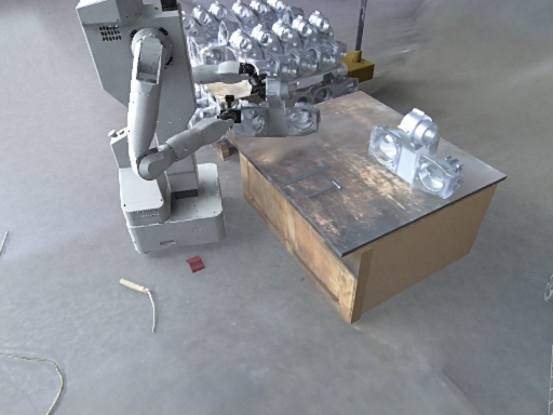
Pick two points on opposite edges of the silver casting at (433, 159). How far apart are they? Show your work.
Actual span: about 44.3 cm
Endpoints: (382, 124), (463, 180)
Span in the image = sqrt((463 - 382)^2 + (180 - 124)^2) = 98 px
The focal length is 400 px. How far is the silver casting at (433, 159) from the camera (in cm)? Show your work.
Depth = focal length * actual span / span in the image = 400 * 44.3 / 98 = 180.8 cm
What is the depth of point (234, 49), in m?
2.72
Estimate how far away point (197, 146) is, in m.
1.78
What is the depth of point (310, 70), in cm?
296.5
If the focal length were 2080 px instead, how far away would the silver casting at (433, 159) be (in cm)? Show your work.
Depth = focal length * actual span / span in the image = 2080 * 44.3 / 98 = 940.2 cm
